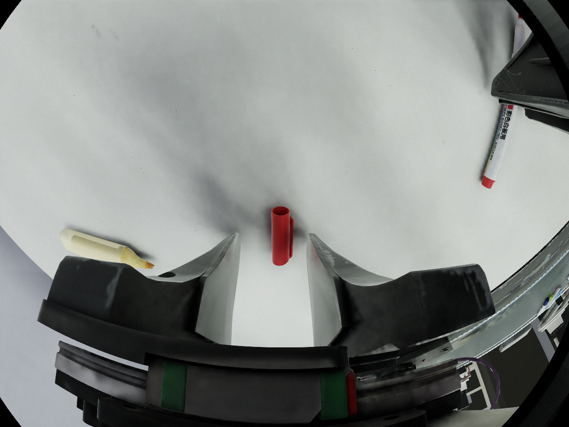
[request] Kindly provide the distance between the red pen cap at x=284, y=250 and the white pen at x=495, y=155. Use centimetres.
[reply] 16.4cm.
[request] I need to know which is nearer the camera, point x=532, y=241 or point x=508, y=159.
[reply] Point x=508, y=159.
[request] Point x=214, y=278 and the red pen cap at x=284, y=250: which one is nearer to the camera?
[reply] Point x=214, y=278.
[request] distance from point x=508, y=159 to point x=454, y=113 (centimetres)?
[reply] 7.6cm.
